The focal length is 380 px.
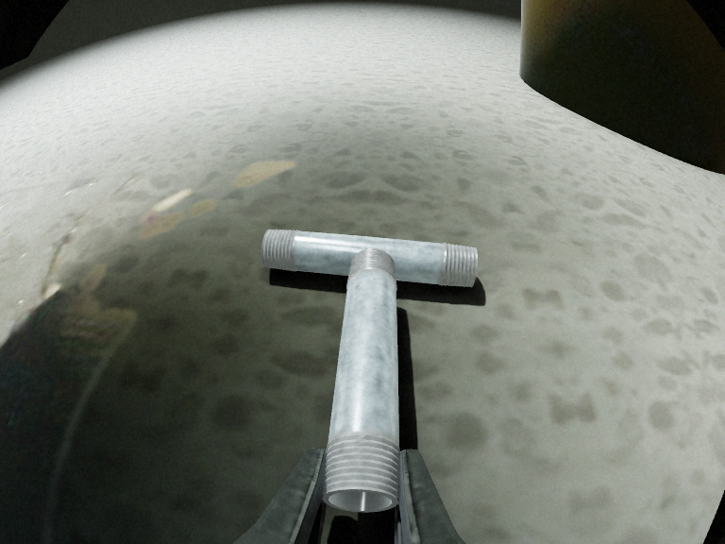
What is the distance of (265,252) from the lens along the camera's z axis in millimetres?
172

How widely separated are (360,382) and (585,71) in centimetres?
43.7

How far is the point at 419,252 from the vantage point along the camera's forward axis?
6.52 inches

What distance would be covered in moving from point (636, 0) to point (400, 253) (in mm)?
377

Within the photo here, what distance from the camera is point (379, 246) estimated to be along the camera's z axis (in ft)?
0.550

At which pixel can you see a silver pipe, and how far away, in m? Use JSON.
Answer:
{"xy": [424, 263], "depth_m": 0.165}

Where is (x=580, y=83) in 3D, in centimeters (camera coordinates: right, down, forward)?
(25.6, -22.2, 35.5)

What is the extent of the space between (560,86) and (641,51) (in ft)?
0.407

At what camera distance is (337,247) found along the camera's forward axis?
6.64 inches

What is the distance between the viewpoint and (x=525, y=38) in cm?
42.7

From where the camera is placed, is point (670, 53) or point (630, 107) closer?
point (670, 53)

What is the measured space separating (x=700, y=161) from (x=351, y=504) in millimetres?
499

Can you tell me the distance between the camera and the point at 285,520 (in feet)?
0.200

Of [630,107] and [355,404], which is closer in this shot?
[355,404]

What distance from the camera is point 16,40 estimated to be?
0.009 metres

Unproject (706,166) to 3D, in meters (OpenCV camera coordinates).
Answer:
(0.415, -0.127, 0.308)

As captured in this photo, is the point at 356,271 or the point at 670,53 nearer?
the point at 356,271

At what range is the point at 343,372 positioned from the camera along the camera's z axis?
107 mm
